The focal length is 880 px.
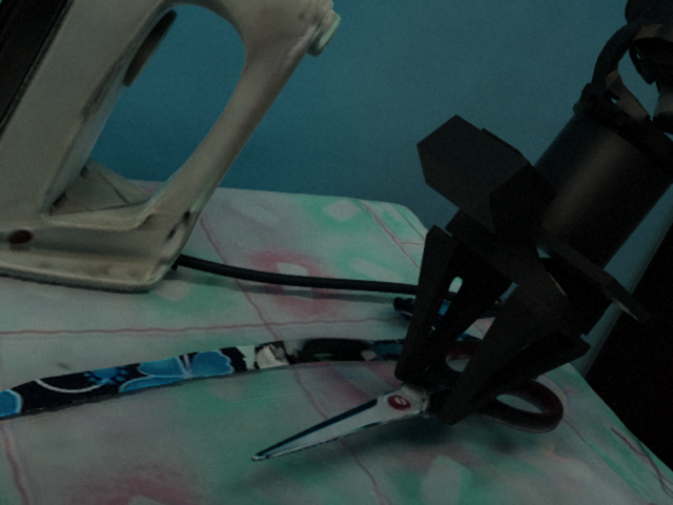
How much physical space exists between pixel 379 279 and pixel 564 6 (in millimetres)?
321

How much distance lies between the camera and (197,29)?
0.60 metres

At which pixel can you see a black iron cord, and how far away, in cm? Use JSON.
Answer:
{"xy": [404, 290], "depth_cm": 55.9}

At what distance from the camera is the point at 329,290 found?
555mm

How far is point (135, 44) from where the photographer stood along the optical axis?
41.5 centimetres

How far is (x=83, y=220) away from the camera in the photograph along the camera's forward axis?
1.514 feet

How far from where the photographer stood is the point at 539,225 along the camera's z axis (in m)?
0.40

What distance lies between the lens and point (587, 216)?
0.40 meters

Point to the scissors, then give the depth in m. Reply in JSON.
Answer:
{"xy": [428, 386], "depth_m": 0.437}

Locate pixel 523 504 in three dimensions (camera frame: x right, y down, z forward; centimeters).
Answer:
(9.2, 12.4, 43.3)

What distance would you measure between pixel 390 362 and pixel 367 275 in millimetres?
98

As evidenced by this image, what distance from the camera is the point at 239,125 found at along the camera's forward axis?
0.45m

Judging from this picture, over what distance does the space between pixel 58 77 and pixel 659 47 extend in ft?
0.90

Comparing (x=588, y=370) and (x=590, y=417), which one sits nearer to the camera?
(x=590, y=417)

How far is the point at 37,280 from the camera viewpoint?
46.2cm

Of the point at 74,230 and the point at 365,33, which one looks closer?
the point at 74,230

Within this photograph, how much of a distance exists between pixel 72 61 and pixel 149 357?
5.76 inches

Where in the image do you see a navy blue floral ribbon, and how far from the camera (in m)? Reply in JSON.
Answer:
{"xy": [211, 362], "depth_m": 0.445}

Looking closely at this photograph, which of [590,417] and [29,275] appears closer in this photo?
[29,275]

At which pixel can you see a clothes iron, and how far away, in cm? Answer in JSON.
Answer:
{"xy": [18, 154], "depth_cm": 42.3}

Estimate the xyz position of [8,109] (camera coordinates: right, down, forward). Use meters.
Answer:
(-0.153, -0.067, 0.411)
